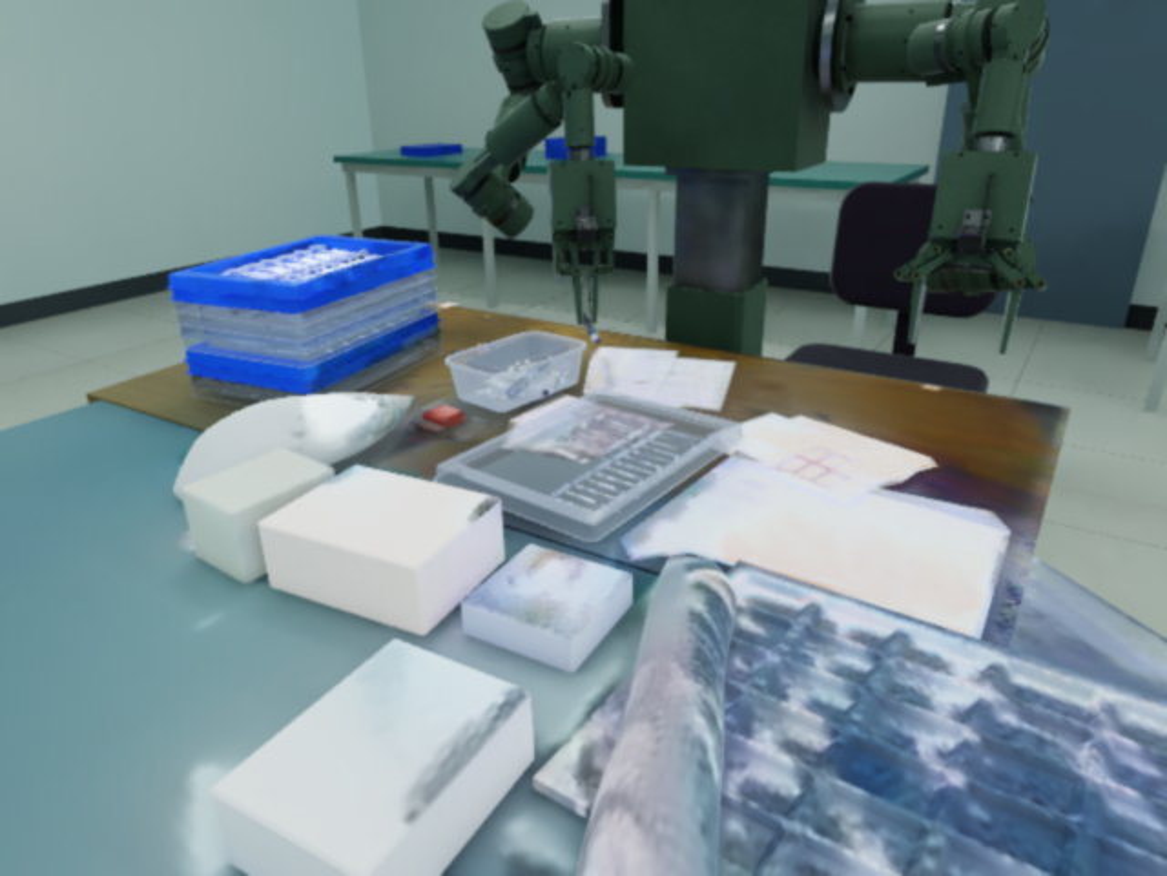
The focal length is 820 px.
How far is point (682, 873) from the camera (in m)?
0.419
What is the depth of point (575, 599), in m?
0.657
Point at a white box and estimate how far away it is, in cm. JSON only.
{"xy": [343, 805], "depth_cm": 44.2}
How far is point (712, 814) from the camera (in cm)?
46.5
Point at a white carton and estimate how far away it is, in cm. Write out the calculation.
Pixel: (349, 555)
Endpoints: (260, 520), (490, 573)
Apparent size = √((490 - 260)² + (573 - 520)²) = 236 px
Physical size ≈ 20.3 cm
Distance from the camera = focal length × physical size / apparent size = 820 × 20.3 / 236 = 70.5 cm
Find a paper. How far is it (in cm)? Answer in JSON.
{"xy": [856, 471], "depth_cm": 91.6}
